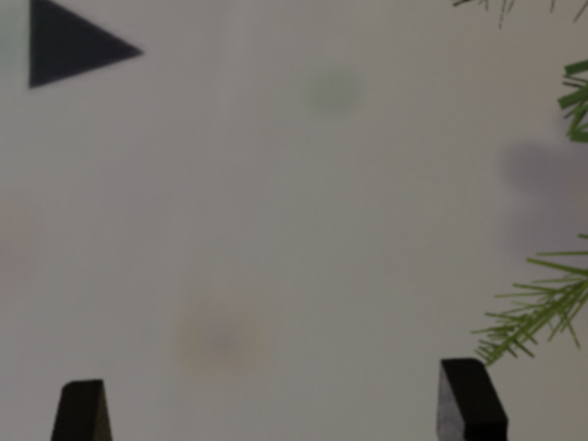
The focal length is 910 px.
Input: Depth reading at point (440, 413)? A rough figure will do.
Output: That's 7 inches.
Input: Say the depth of point (75, 390). A rough figure will do.
Output: 7 inches from the camera.
Input: Is point (93, 416) out past 4.2 inches from the camera?
Output: yes
